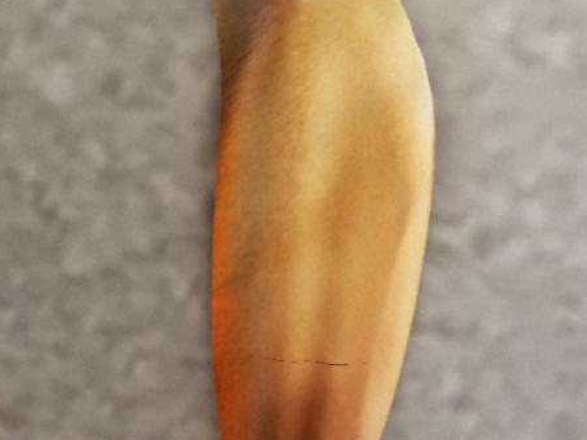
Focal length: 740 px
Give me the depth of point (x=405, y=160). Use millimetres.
Approximately 258 mm
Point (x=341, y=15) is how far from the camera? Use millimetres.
Approximately 249 mm
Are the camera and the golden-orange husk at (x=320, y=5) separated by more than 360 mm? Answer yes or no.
No
